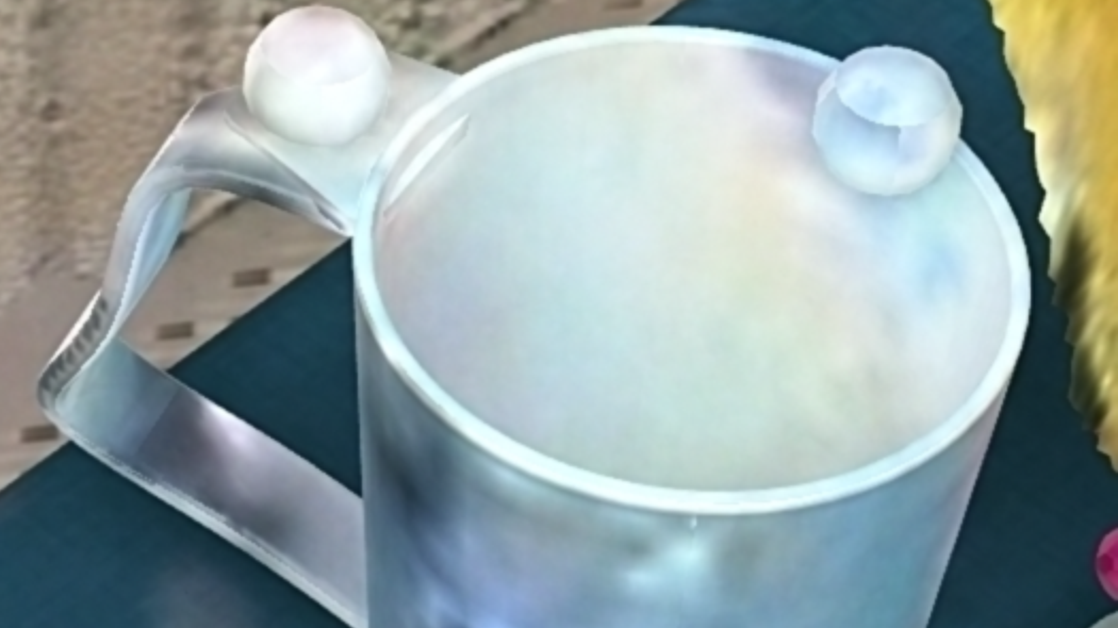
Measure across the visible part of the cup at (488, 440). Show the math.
Physical size ≈ 10.8 cm
Opposite edges: (89, 304), (936, 593)
Size in the image = sqrt((936 - 89)^2 + (593 - 304)^2) = 895 px
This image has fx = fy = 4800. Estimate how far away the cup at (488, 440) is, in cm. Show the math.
Distance from the camera = focal length * physical size / size in the image = 4800 * 10.8 / 895 = 57.9 cm
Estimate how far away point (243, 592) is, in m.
0.664
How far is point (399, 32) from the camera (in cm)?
133.3
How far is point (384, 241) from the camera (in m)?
0.569
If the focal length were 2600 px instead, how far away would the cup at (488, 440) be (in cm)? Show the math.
Distance from the camera = focal length * physical size / size in the image = 2600 * 10.8 / 895 = 31.4 cm
